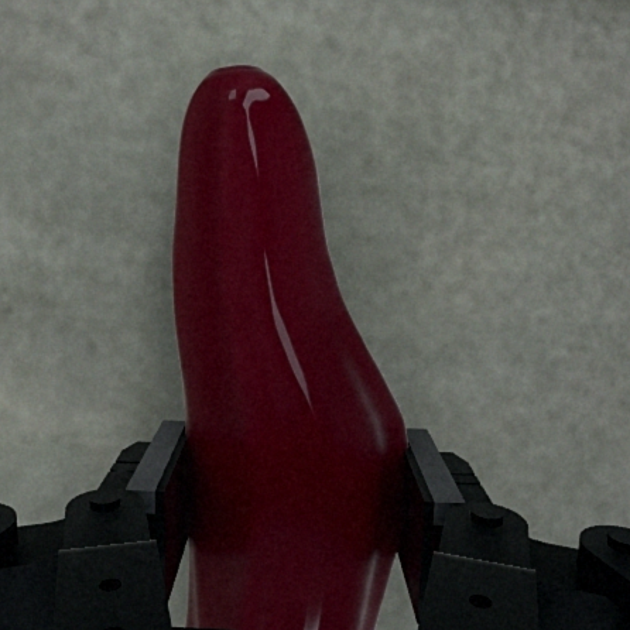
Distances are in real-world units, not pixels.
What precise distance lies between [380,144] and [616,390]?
100mm

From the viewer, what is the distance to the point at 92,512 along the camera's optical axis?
107mm

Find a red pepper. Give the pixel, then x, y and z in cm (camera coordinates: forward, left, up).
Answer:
[301,516], at (12.7, 0.3, -3.5)

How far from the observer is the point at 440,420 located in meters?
0.201

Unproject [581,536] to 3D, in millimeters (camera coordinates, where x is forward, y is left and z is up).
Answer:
(108, -38, -32)

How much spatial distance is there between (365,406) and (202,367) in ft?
0.101

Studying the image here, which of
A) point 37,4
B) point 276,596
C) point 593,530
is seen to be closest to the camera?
point 593,530

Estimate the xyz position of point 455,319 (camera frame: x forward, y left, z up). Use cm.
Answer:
(19.7, -3.8, -0.1)

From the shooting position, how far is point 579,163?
0.649 feet

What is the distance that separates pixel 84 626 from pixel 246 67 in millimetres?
93

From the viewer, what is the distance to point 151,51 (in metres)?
0.165

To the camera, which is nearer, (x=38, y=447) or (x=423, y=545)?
(x=423, y=545)

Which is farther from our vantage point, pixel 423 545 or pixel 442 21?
pixel 442 21

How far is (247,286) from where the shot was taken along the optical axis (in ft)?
0.416

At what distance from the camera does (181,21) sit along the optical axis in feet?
0.545

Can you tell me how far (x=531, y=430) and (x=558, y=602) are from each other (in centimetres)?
10.9

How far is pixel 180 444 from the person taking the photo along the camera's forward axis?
13.7 cm

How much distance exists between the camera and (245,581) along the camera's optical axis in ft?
0.429
